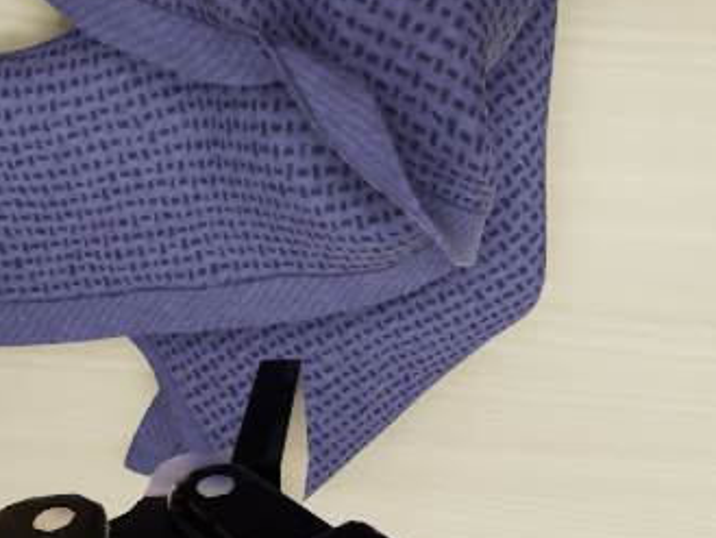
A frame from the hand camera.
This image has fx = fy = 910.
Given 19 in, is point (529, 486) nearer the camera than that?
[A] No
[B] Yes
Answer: [B] Yes
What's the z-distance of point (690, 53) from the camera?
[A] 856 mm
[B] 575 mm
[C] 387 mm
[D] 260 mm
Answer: [D] 260 mm
